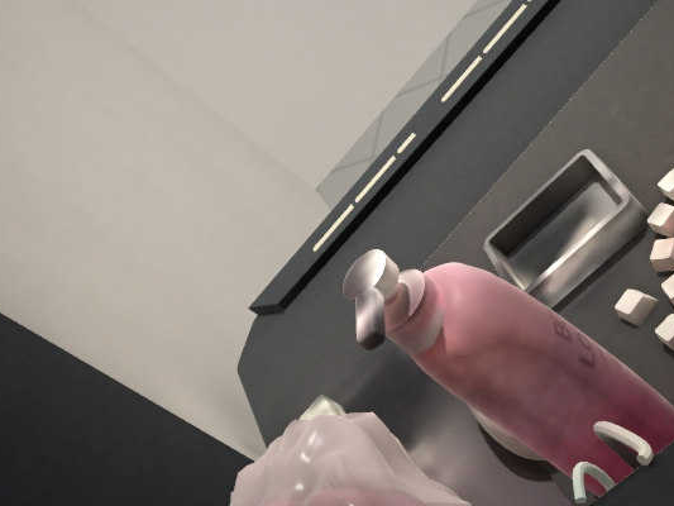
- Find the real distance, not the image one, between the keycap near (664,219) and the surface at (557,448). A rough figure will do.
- 20 centimeters
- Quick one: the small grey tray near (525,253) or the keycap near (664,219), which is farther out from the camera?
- The small grey tray
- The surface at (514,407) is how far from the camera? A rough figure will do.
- 42 centimeters
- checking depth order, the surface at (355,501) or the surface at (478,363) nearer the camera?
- The surface at (478,363)
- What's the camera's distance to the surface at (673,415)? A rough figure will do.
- 45 centimeters
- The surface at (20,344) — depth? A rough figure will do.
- 63 centimeters
